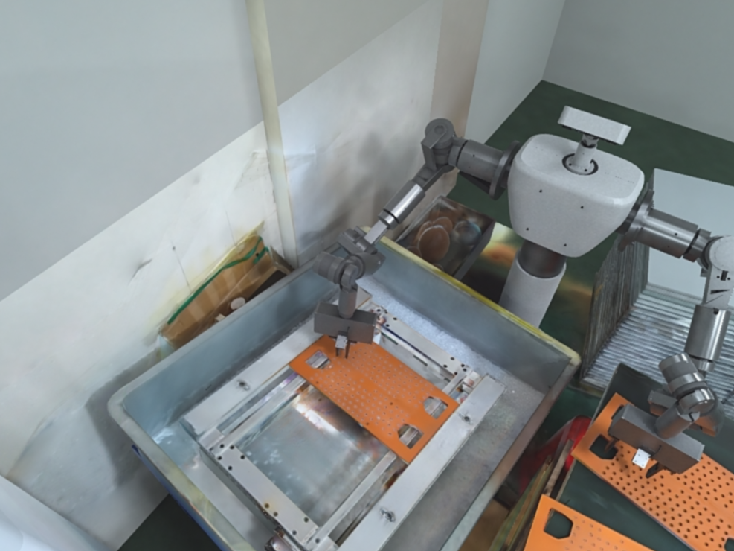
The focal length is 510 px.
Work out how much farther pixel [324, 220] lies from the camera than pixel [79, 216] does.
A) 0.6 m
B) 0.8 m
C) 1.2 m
B)
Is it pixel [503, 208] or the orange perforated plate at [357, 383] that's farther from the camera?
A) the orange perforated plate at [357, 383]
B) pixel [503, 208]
B)
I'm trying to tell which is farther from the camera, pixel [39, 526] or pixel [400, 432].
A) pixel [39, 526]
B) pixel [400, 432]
B)
